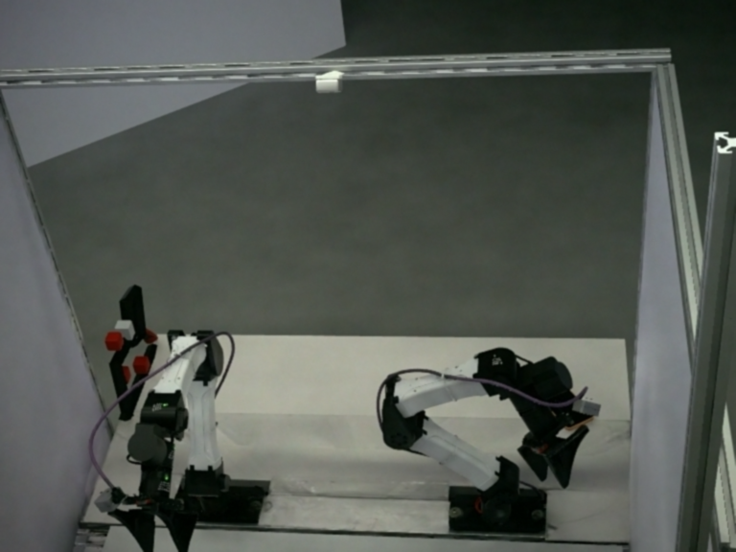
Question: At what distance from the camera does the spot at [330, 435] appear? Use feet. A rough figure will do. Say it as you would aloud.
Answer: Nine feet

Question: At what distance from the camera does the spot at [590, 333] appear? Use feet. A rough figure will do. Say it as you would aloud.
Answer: Fourteen feet

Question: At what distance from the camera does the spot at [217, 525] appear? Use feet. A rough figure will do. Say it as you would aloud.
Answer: Nine feet

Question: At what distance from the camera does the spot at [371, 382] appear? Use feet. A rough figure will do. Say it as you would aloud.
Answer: Ten feet

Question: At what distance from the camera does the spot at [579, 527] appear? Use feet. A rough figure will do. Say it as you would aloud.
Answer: Eight feet

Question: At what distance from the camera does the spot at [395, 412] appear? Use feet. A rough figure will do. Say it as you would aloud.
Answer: Eight feet

